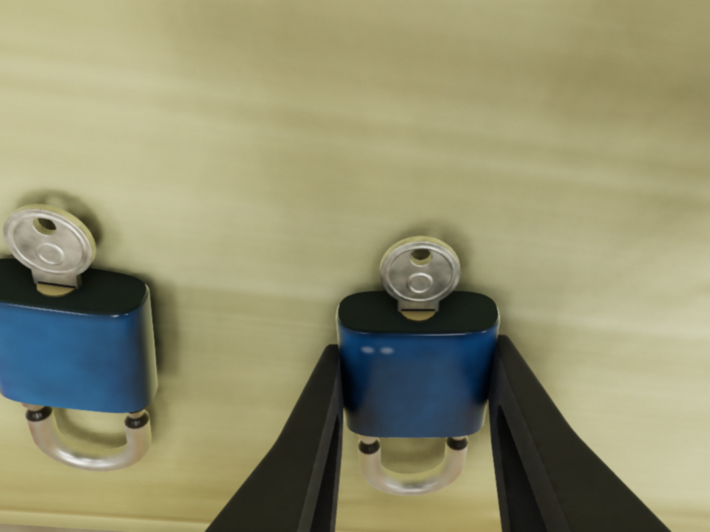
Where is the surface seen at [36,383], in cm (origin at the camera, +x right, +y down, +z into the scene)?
(-6.9, 2.6, 12.8)

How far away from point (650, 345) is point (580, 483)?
0.215ft

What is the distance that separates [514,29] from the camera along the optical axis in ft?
0.295

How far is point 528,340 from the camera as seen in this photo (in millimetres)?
134

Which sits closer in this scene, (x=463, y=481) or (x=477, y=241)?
(x=477, y=241)

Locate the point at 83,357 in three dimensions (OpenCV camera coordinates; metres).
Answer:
(-0.057, 0.019, 0.123)

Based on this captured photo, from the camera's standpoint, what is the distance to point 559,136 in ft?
0.331

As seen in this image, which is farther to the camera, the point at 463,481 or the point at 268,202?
the point at 463,481

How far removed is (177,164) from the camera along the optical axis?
4.28 inches

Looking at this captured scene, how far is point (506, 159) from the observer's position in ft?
0.342

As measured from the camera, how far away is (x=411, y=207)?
112mm

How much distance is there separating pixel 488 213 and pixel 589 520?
59 millimetres

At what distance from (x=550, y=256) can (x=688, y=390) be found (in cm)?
6.3

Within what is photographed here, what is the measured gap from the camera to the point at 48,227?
0.120 metres

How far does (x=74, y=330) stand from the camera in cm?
11.8

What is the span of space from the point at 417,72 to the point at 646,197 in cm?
5.3

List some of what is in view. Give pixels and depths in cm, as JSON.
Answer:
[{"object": "blue padlock", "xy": [413, 385], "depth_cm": 12.2}, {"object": "silver key", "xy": [23, 236], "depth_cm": 11.2}]

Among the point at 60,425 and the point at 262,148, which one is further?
the point at 60,425
